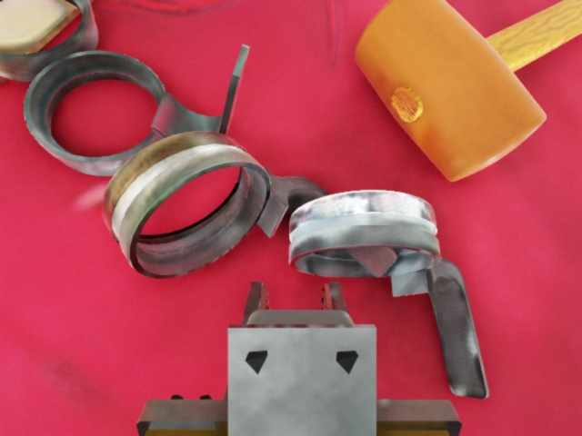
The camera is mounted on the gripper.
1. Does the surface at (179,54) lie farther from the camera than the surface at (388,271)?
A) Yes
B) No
A)
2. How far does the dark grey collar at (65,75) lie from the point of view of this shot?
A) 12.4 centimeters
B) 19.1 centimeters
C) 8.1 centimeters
B)
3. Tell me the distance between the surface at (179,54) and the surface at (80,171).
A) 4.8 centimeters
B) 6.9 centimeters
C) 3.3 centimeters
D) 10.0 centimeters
D)
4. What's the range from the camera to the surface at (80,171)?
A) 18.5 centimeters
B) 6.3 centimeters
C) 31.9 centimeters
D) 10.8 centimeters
A)
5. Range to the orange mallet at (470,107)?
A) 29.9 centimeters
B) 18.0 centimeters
B)
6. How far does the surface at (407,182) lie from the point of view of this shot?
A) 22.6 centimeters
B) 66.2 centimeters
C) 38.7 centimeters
A)
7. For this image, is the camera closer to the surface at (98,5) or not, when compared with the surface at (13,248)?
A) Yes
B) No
B)
